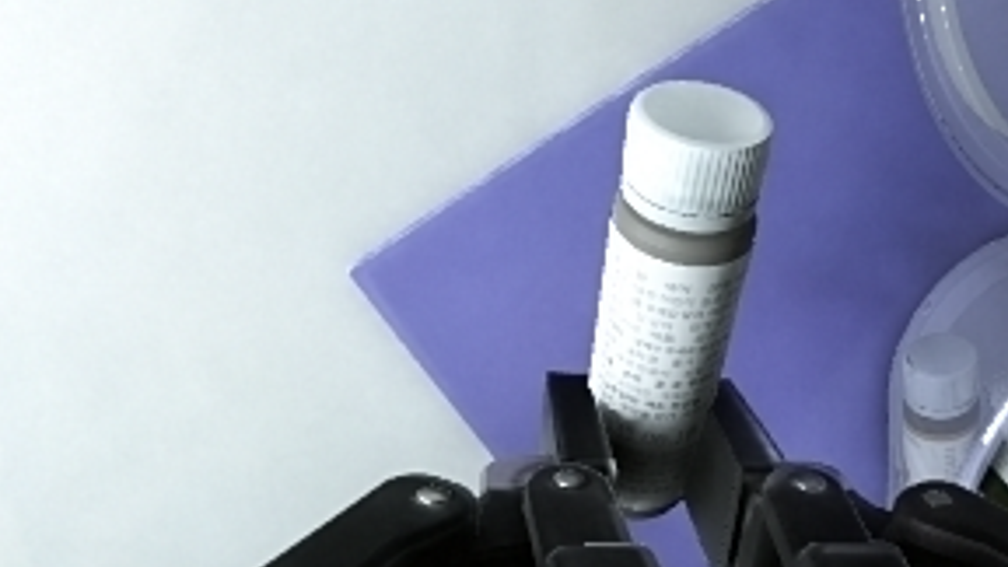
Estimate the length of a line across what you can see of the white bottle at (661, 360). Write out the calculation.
Real size ≈ 2.1 cm
Edges: (595, 346), (720, 373)
Size in the image = √((720 - 595)² + (373 - 346)²) = 128 px
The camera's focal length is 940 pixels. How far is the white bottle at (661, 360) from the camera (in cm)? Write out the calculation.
Distance = focal length × real size / size in the image = 940 × 2.1 / 128 = 15.4 cm
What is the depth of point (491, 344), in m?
0.217
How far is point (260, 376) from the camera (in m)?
0.218
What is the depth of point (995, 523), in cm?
10.9
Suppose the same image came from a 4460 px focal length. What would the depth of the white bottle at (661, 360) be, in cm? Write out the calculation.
Distance = focal length × real size / size in the image = 4460 × 2.1 / 128 = 73.2 cm
